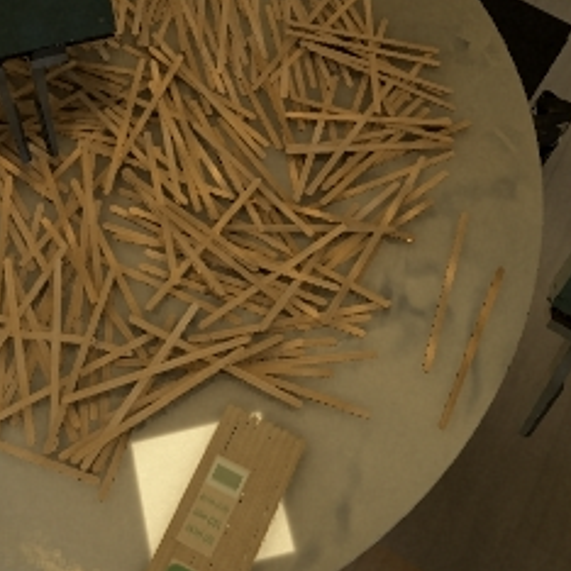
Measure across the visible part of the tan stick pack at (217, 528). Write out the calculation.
Actual size ≈ 6.0 cm
Endpoints: (176, 508), (260, 549)
Apparent size = √((260 − 176)² + (549 − 508)²) = 93 px
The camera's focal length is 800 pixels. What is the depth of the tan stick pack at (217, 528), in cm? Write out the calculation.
Depth = focal length × actual size / apparent size = 800 × 6.0 / 93 = 51.6 cm
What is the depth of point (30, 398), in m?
0.553
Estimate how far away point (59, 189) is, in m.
0.635
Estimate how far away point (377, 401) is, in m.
0.564
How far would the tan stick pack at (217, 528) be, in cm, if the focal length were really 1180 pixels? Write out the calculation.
Depth = focal length × actual size / apparent size = 1180 × 6.0 / 93 = 76.1 cm
